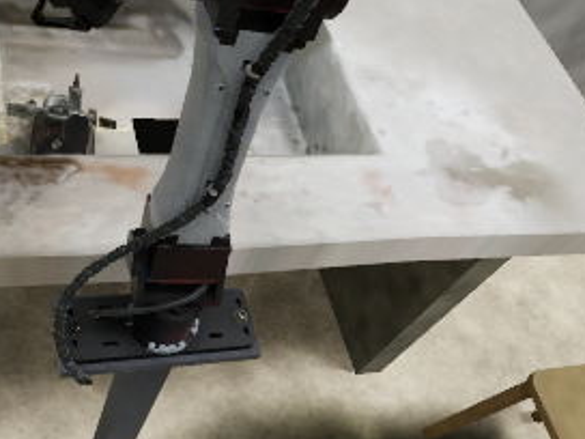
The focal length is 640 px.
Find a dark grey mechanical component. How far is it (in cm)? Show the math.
Pixel: (78, 130)
Opposite edges: (23, 140), (94, 109)
Apparent size = sqrt((94 - 23)^2 + (140 - 109)^2) = 77 px
True size: about 11.5 cm
Distance from the camera = focal length * true size / apparent size = 640 * 11.5 / 77 = 95.6 cm
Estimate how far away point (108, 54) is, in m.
1.103
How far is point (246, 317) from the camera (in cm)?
68.8
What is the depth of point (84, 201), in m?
0.733
